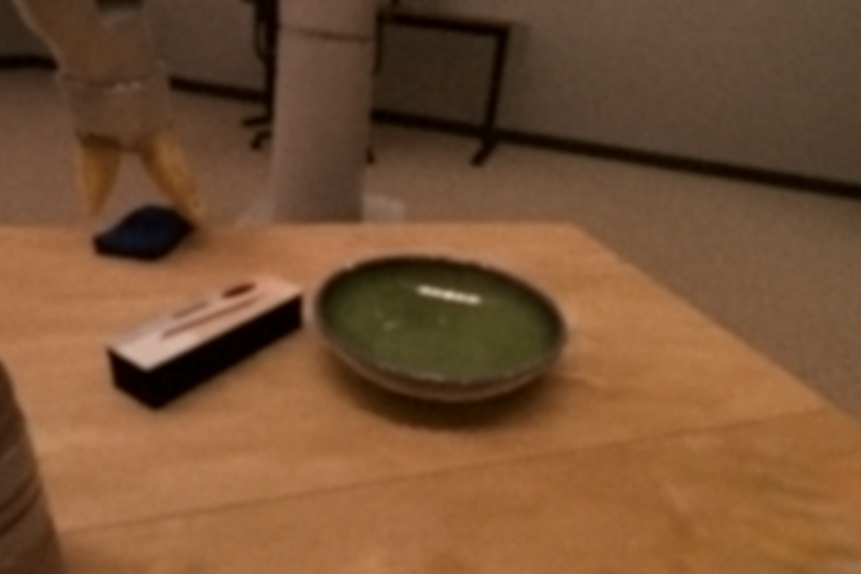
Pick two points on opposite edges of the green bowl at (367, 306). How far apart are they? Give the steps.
Real size ≈ 19.9 cm
Opposite edges: (314, 316), (567, 337)
Size in the image = √((567 − 314)² + (337 − 316)²) = 254 px
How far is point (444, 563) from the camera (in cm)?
29.6
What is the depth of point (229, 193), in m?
2.16
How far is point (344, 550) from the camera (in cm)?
29.7
